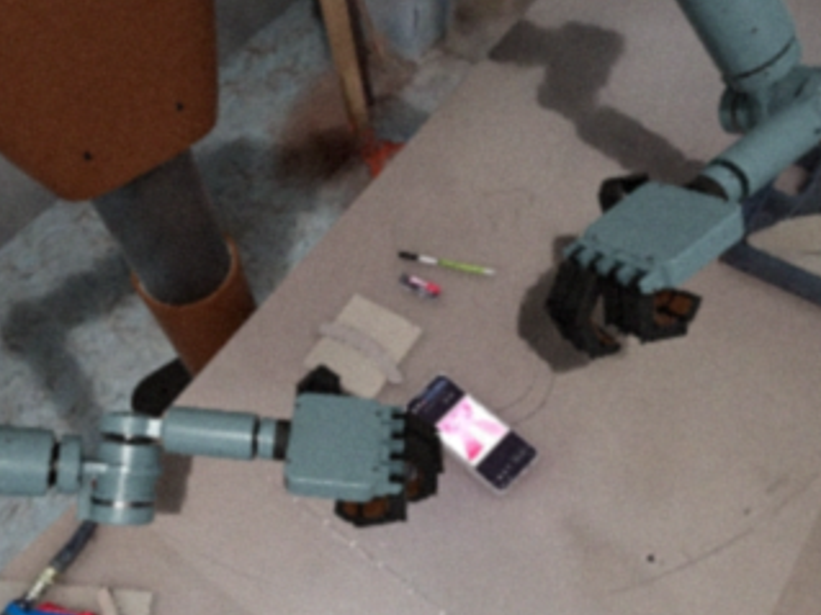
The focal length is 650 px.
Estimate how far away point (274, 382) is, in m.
0.862
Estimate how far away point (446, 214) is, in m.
0.955
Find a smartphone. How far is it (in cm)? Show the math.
Pixel: (479, 438)
Opposite edges: (422, 388), (521, 475)
Size in pixels = √((521 - 422)² + (475 - 388)²) = 132 px
Real size ≈ 16.0 cm
Distance from the camera = focal length × real size / size in pixels = 650 × 16.0 / 132 = 78.8 cm
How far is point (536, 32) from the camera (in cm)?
110.7
